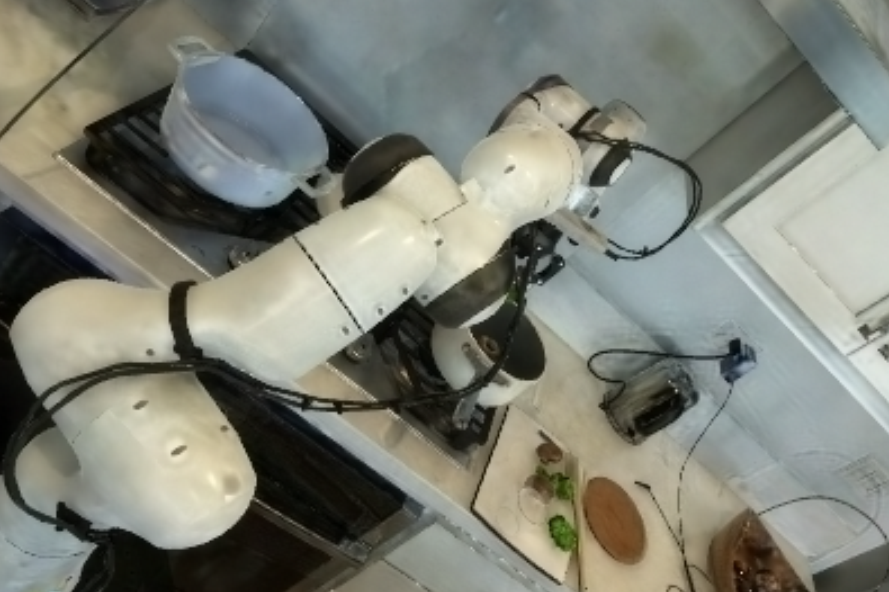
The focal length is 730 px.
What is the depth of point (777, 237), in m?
1.193
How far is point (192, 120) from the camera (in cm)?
102.6
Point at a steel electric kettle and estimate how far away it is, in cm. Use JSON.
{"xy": [667, 390], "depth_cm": 160.0}
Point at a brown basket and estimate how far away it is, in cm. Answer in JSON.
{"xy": [750, 543], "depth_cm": 181.1}
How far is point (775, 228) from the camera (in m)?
1.186
